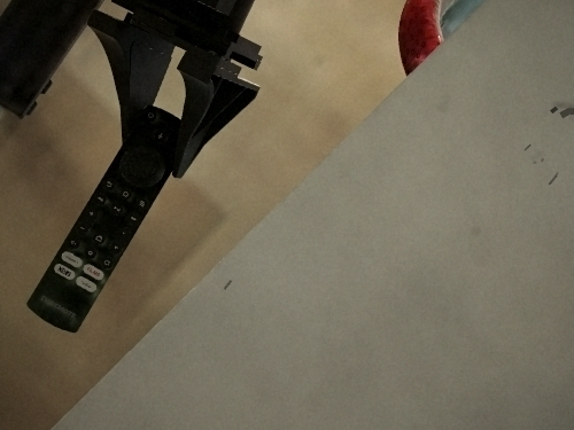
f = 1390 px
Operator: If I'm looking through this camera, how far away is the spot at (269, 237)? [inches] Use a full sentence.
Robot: The spot at (269, 237) sits 32.1 inches from the camera.
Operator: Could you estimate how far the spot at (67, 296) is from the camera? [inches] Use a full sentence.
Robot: The camera sees the spot at (67, 296) at a depth of 34.8 inches.
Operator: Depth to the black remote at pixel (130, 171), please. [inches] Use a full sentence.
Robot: The black remote at pixel (130, 171) has a depth from the camera of 35.5 inches.
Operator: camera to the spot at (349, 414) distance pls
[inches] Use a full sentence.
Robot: The distance from the camera to the spot at (349, 414) is 31.4 inches.
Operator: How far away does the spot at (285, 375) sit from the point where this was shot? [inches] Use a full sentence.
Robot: Looking through the camera, the spot at (285, 375) is about 31.5 inches away.
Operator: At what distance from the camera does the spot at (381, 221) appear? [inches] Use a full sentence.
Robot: The image puts the spot at (381, 221) at a depth of 32.4 inches.
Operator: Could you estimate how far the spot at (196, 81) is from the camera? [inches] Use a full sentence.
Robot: In this image, the depth of the spot at (196, 81) is roughly 32.6 inches.
